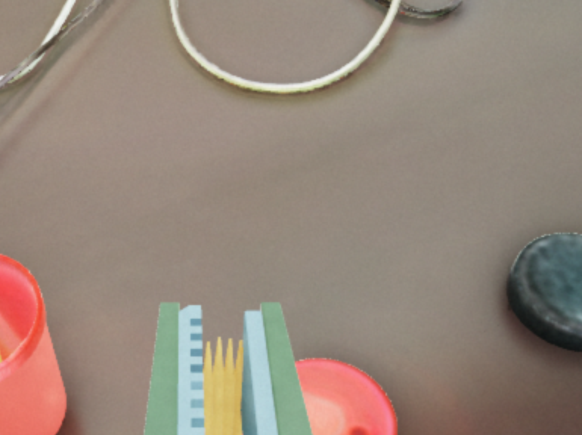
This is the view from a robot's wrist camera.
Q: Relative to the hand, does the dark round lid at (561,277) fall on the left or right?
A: Right.
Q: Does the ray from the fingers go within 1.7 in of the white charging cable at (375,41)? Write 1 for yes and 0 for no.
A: 0
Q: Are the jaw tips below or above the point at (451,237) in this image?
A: Below.
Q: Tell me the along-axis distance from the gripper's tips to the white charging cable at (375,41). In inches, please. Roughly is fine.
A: 12 in.
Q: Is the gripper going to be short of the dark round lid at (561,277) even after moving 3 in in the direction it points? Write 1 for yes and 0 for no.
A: 1
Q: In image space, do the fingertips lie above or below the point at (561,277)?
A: Below.
